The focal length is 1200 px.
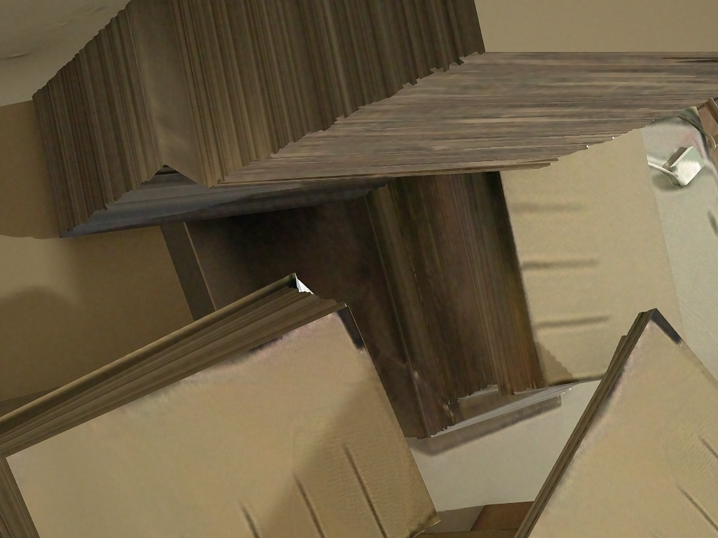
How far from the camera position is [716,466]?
1.07 metres

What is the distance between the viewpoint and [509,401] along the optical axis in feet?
4.17

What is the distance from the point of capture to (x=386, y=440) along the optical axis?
1027mm

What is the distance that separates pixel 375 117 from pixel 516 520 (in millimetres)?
596

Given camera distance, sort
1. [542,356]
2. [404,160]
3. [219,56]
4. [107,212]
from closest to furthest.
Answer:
[219,56]
[404,160]
[107,212]
[542,356]

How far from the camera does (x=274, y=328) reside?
3.292 feet

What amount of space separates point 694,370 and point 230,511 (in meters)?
0.44

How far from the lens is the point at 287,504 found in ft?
3.15

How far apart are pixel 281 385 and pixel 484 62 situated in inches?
15.31

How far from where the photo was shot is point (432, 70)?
27.39 inches

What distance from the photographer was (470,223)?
1.16m

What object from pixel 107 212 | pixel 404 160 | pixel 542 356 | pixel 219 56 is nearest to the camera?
pixel 219 56

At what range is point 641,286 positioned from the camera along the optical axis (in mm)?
1204

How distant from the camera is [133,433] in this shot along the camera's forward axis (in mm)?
902

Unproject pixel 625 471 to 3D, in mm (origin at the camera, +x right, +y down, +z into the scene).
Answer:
(223, 170, 1010)

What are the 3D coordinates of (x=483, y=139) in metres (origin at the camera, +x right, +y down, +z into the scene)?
(0.097, -0.101, 0.934)

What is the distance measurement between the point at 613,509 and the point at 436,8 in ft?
1.62

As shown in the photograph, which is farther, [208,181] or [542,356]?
[542,356]

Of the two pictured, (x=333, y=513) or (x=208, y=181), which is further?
(x=333, y=513)

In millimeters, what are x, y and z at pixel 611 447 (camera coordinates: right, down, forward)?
(212, 150, 1008)

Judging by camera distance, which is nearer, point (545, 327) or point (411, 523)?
point (411, 523)

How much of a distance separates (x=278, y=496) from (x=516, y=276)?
318 mm

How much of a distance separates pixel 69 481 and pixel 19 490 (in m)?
0.04
